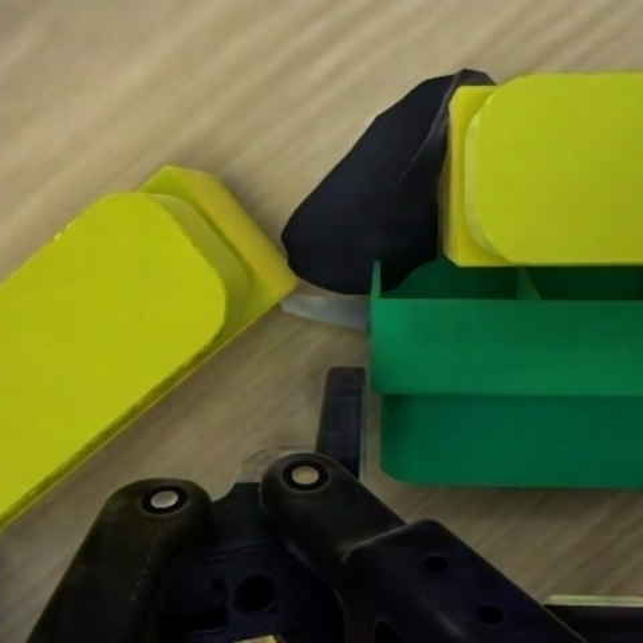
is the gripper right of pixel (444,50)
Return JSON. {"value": true}
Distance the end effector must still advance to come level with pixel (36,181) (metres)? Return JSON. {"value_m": 0.030}
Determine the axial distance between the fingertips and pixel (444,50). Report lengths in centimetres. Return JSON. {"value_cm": 3.7}
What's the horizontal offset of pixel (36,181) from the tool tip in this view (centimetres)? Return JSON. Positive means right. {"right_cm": -11.3}
